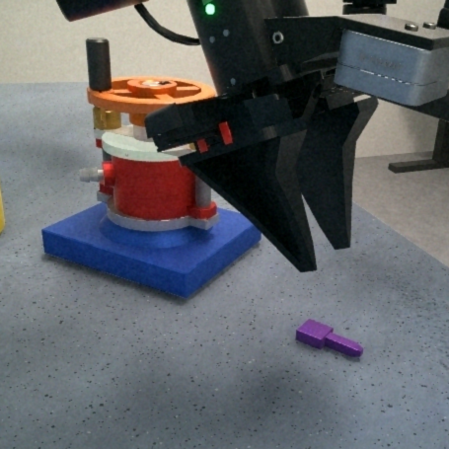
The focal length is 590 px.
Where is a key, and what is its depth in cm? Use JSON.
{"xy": [310, 336], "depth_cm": 39.1}
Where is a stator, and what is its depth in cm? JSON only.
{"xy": [137, 188], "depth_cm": 44.7}
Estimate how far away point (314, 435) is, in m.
0.322
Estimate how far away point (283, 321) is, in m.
0.422
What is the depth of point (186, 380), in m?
0.356
